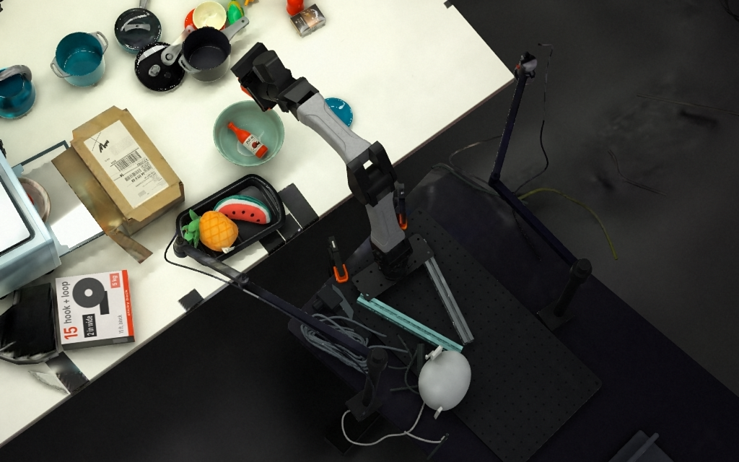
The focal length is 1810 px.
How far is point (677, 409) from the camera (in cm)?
423.6
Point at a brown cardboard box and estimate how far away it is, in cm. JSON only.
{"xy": [141, 185], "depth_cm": 417.5}
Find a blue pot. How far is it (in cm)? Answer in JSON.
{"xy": [73, 65], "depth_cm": 439.0}
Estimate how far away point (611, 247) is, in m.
5.127
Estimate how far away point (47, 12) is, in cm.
443.4
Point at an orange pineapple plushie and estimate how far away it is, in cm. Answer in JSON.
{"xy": [214, 235], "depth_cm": 418.4}
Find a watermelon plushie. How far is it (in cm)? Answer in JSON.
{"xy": [246, 205], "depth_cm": 424.5}
